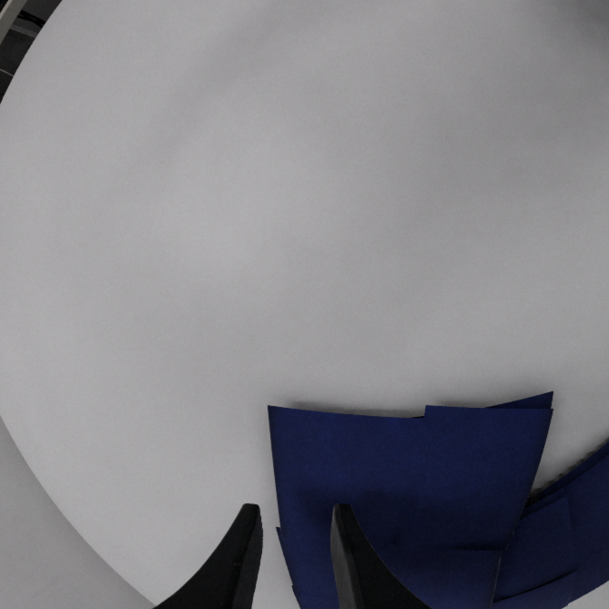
How far away from the viewer does pixel x=200, y=463 sit?
Answer:
15.2 cm
How far away from the viewer does pixel x=63, y=151 sit?
Answer:
14.5 cm
How far away from the viewer does pixel x=290, y=602 sit?
Answer:
16.7 cm
